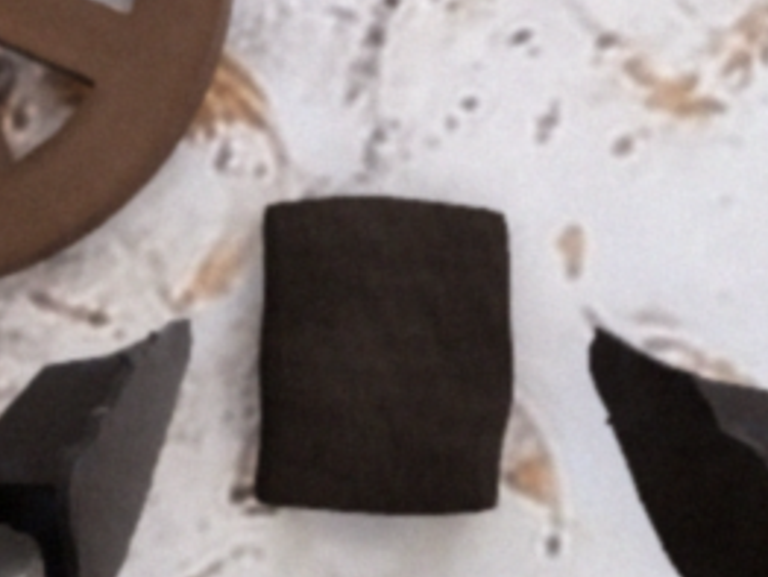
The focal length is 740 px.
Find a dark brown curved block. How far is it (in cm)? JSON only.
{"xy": [429, 329], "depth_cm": 13.1}
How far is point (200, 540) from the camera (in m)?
0.137
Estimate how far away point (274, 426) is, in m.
0.132
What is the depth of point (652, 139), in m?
0.142
